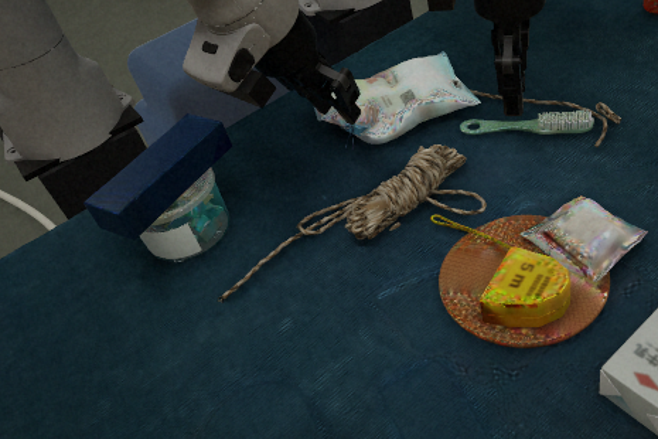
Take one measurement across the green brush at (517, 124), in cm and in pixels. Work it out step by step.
Real size ≈ 16.1 cm
Edge pixels: (460, 127), (594, 121)
Size in pixels = √((594 − 460)² + (127 − 121)²) = 134 px
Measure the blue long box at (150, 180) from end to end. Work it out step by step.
Real size ≈ 16.2 cm
Edge pixels: (102, 228), (214, 119)
Size in pixels = √((214 − 102)² + (228 − 119)²) = 156 px
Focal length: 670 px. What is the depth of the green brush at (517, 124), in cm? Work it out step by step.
Depth = focal length × real size ÷ size in pixels = 670 × 16.1 ÷ 134 = 80.5 cm
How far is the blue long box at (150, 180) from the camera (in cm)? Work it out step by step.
Depth = focal length × real size ÷ size in pixels = 670 × 16.2 ÷ 156 = 69.6 cm
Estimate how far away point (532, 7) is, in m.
0.676
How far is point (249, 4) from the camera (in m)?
0.609
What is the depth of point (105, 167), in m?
0.951
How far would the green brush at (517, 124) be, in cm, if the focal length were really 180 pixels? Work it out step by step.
Depth = focal length × real size ÷ size in pixels = 180 × 16.1 ÷ 134 = 21.6 cm
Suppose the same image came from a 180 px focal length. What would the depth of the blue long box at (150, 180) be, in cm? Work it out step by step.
Depth = focal length × real size ÷ size in pixels = 180 × 16.2 ÷ 156 = 18.7 cm
